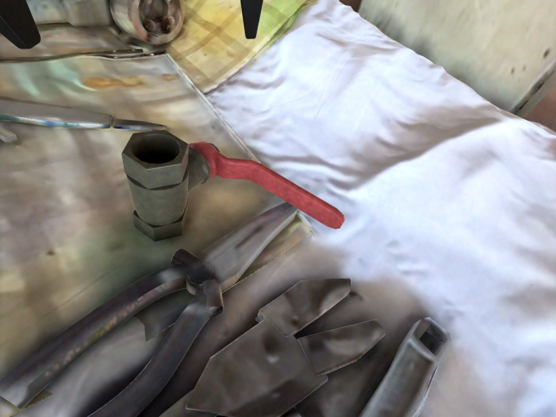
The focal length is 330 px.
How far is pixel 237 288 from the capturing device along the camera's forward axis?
0.17m

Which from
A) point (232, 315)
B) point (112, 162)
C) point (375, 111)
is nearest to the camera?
point (232, 315)

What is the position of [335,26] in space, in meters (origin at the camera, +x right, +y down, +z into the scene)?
(0.049, -0.157, 0.280)

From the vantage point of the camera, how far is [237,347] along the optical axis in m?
0.14

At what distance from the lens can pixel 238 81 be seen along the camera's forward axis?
0.28m

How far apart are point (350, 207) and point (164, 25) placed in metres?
0.23

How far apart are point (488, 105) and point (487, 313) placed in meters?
0.14

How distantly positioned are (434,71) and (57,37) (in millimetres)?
302

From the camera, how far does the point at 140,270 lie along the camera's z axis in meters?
0.17

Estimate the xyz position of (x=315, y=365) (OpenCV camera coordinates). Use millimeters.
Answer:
(16, 69, 143)

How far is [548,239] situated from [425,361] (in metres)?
0.10

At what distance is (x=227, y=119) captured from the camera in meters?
0.26

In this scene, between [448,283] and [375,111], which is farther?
[375,111]

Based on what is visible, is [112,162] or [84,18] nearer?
[112,162]

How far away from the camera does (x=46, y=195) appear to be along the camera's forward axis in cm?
17.9

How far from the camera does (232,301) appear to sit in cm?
16.6

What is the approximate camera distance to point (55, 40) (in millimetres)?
262
